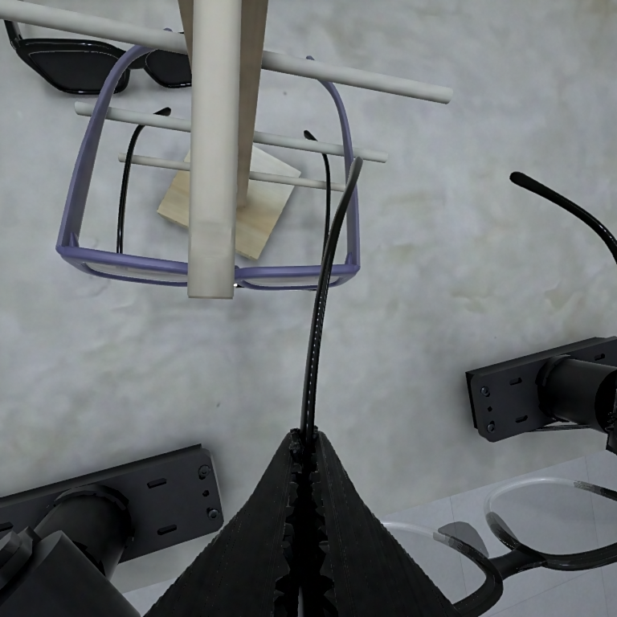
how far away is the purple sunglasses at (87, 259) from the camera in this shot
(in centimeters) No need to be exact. 15 centimeters
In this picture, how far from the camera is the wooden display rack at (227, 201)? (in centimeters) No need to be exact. 6 centimeters
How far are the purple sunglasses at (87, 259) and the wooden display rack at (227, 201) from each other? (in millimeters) 126 millimeters
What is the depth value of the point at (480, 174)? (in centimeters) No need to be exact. 37 centimeters
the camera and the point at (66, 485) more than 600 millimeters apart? No
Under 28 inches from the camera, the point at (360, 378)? Yes
